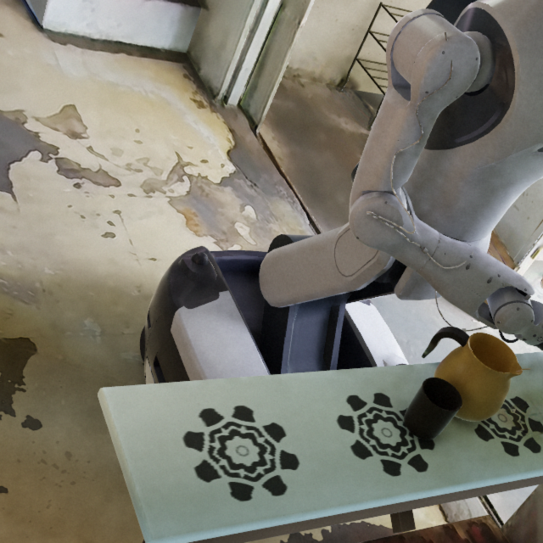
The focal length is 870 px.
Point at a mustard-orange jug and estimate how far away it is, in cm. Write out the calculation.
Position in the image: (466, 368)
Opposite edges: (452, 326), (498, 410)
Apparent span = √((498 - 452)² + (410 - 326)²) = 96 px
Actual span ≈ 16.3 cm
Distance = focal length × actual span / apparent span = 870 × 16.3 / 96 = 147.7 cm
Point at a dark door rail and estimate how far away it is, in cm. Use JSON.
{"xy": [315, 224], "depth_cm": 323.9}
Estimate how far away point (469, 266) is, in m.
1.536
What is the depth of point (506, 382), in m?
1.475
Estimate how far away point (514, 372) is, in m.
1.488
